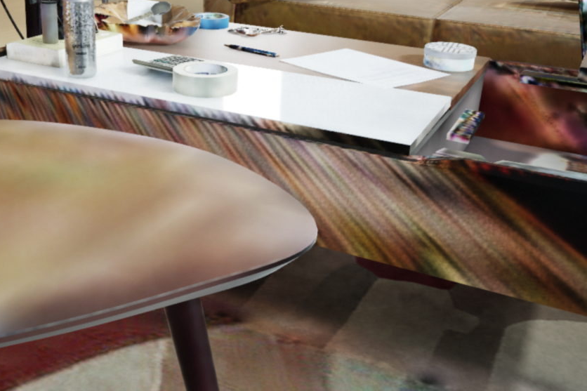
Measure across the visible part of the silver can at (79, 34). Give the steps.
Physical size ≈ 5.6 cm
Edges: (64, 35), (95, 33)
Apparent size = √((95 - 64)² + (35 - 33)²) = 31 px
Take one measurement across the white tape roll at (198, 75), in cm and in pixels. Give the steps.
Physical size ≈ 11.5 cm
Edges: (172, 79), (238, 79)
Apparent size = 238 - 172 = 66 px
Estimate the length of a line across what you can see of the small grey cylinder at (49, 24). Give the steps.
Physical size ≈ 8.5 cm
Edges: (48, 0), (50, 44)
Apparent size = √((50 - 48)² + (44 - 0)²) = 44 px
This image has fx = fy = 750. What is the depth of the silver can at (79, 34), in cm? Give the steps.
Depth = focal length × physical size / apparent size = 750 × 5.6 / 31 = 135.5 cm
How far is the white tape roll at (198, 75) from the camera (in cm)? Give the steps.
Depth = focal length × physical size / apparent size = 750 × 11.5 / 66 = 130.7 cm
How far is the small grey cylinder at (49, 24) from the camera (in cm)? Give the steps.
Depth = focal length × physical size / apparent size = 750 × 8.5 / 44 = 144.9 cm
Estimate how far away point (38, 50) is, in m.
1.459
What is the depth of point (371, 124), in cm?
117.7
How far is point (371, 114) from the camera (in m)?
1.225
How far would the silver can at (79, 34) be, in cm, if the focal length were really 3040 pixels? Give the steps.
Depth = focal length × physical size / apparent size = 3040 × 5.6 / 31 = 549.2 cm
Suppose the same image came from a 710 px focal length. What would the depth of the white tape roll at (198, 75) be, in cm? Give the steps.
Depth = focal length × physical size / apparent size = 710 × 11.5 / 66 = 123.7 cm
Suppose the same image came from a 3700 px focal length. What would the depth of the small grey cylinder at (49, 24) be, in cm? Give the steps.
Depth = focal length × physical size / apparent size = 3700 × 8.5 / 44 = 714.8 cm
